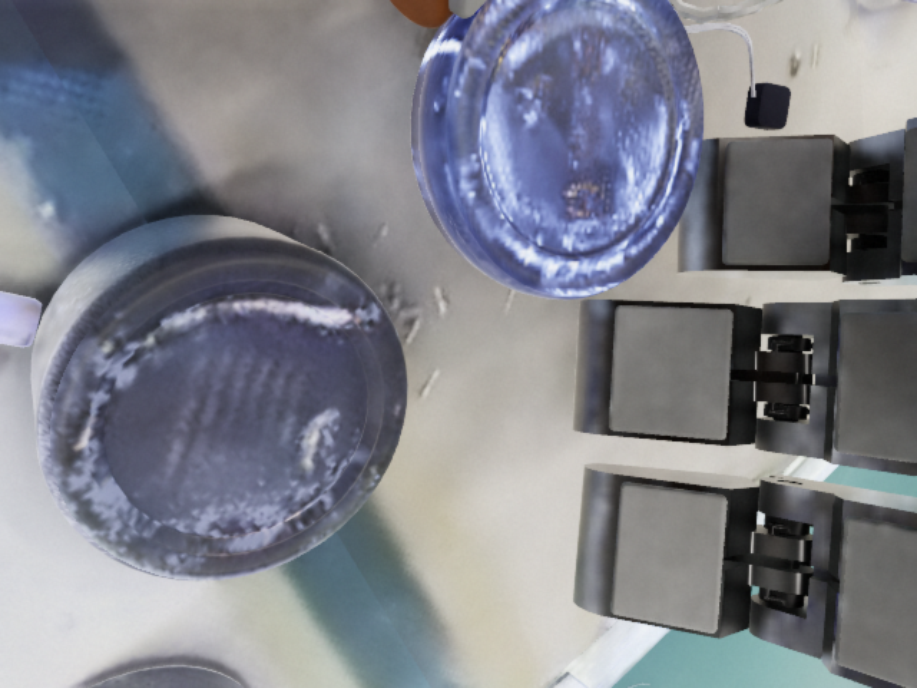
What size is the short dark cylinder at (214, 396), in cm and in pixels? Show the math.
Physical size ≈ 6.2 cm
Edges: (34, 412), (408, 380)
Apparent size = sqrt((408 - 34)^2 + (412 - 380)^2) = 375 px
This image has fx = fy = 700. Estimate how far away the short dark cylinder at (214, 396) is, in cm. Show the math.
Depth = focal length * physical size / apparent size = 700 * 6.2 / 375 = 11.6 cm
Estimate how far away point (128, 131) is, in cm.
12.9
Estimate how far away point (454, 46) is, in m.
0.116
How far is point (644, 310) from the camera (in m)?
0.142
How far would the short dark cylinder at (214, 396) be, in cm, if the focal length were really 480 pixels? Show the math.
Depth = focal length * physical size / apparent size = 480 * 6.2 / 375 = 7.9 cm
